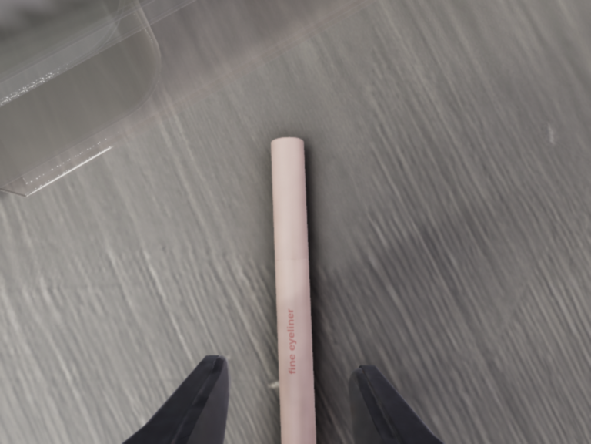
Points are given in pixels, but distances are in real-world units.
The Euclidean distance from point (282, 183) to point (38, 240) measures 9.3 cm.
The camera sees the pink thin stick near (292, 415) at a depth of 15.9 cm.
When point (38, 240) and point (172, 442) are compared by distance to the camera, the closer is point (172, 442).
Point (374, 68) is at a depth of 18.5 cm.
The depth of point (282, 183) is 16.7 cm.
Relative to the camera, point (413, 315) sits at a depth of 17.6 cm.
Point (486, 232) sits 18.0 cm from the camera.
